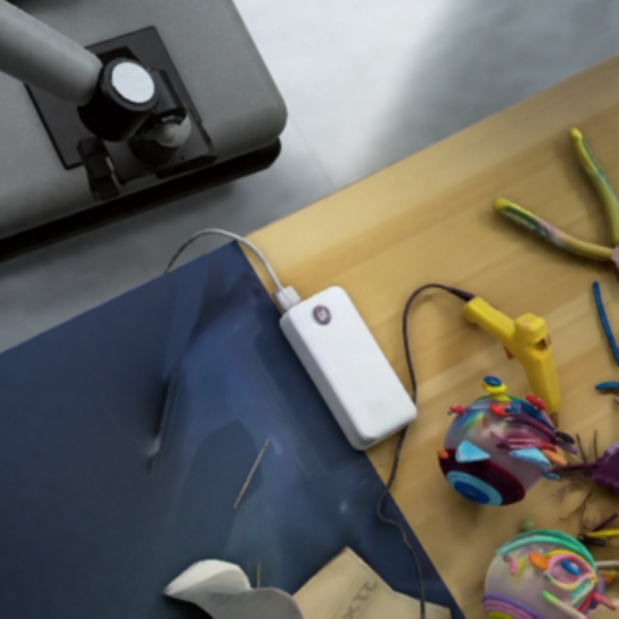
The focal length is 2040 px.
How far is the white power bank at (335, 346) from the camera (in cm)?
193.8
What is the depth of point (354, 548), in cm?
190.8
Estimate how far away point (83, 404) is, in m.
1.886
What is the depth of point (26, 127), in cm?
256.4
